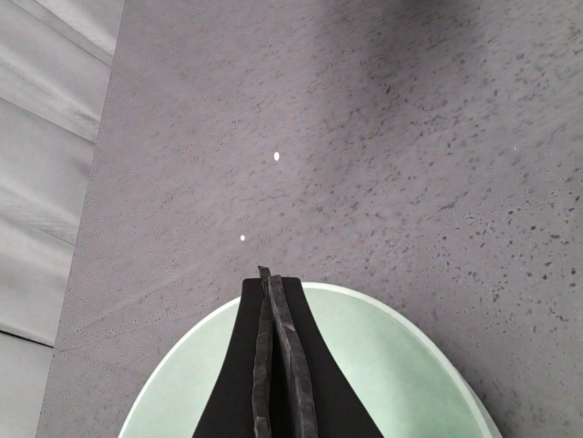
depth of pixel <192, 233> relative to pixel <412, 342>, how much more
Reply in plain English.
Roughly 9.3 inches farther from the camera.

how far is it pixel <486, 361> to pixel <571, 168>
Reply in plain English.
It's about 4.0 inches.

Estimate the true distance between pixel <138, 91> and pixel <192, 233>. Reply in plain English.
Around 8.9 inches.

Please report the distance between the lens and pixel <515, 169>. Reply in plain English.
I'd estimate 12.8 inches.

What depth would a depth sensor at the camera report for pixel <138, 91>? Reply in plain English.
That's 24.9 inches.

